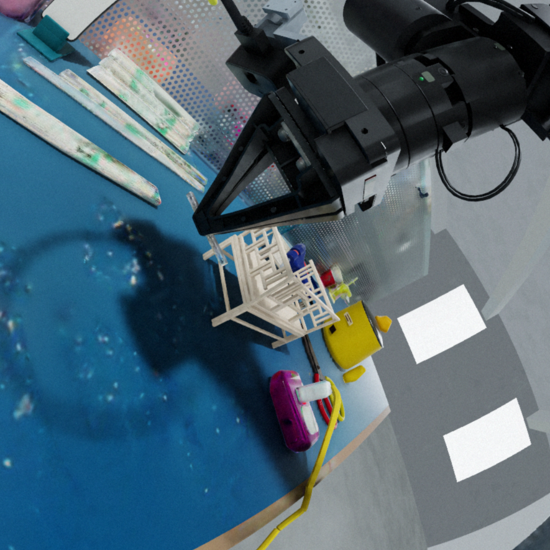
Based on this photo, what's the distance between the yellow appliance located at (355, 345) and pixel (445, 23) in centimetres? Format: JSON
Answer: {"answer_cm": 63.6}
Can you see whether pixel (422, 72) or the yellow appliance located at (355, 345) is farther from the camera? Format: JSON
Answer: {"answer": "yellow appliance located at (355, 345)"}
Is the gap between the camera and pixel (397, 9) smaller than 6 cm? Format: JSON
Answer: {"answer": false}
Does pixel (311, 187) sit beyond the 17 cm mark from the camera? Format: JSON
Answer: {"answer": false}
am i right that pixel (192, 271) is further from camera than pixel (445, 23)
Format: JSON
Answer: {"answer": true}
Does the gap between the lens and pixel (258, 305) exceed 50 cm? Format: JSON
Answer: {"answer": false}
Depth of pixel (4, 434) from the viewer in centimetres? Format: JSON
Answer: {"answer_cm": 7.1}
